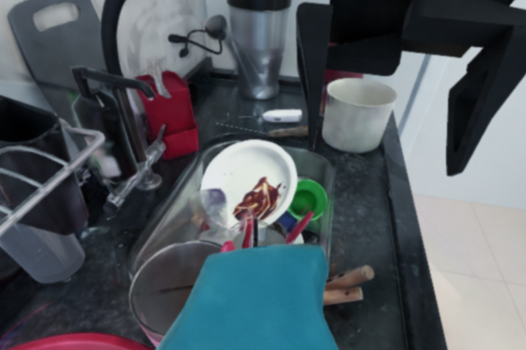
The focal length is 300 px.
(1) How broad is the cream pot at pixel (366, 116)?
A) 13.9 cm
B) 9.1 cm
C) 5.9 cm
Solution: A)
(2) Range to the cream pot at pixel (366, 116)?
A) 140.1 cm
B) 62.8 cm
C) 93.8 cm
Solution: B)
